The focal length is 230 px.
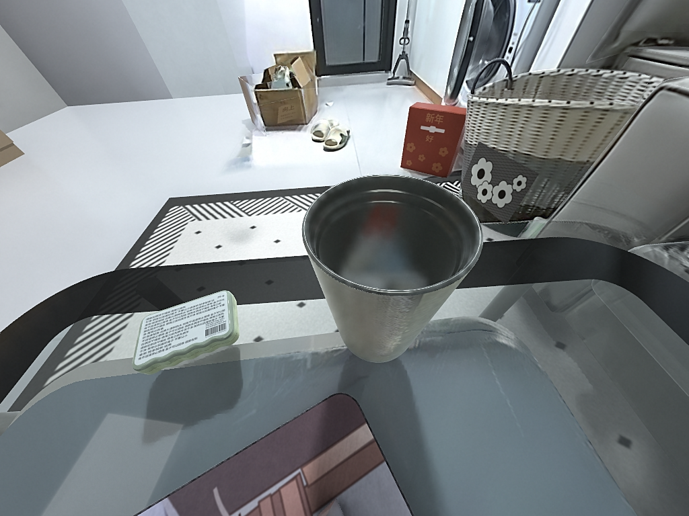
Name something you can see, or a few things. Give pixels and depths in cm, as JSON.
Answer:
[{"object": "pale green case", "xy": [195, 322], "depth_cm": 20.4}, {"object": "cream slipper", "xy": [342, 134], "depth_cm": 152.4}, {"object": "tumbler", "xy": [356, 218], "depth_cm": 15.7}, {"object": "red gift box", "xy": [438, 137], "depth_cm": 106.2}, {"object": "open carton", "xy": [274, 105], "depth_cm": 155.5}]

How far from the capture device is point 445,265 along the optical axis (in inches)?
5.32

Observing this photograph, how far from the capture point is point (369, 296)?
9.2cm

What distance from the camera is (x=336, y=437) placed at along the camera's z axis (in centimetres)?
16.0

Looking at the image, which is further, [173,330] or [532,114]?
[532,114]

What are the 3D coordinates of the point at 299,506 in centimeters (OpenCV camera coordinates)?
(-2.7, 15.1, 14.0)

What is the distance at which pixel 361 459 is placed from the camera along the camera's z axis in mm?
152

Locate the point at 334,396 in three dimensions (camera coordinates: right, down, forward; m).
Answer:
(-0.008, 0.106, 0.176)

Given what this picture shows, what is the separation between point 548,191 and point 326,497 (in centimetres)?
92.1

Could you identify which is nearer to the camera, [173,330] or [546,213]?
[173,330]

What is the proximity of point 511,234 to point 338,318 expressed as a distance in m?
0.972

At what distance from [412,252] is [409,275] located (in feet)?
0.075

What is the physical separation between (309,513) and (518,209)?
3.123ft

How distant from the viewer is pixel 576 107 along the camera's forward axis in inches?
22.18

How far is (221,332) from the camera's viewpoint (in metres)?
0.197

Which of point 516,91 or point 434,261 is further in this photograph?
point 516,91

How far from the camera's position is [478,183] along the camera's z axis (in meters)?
0.840

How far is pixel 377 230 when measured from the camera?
168 mm
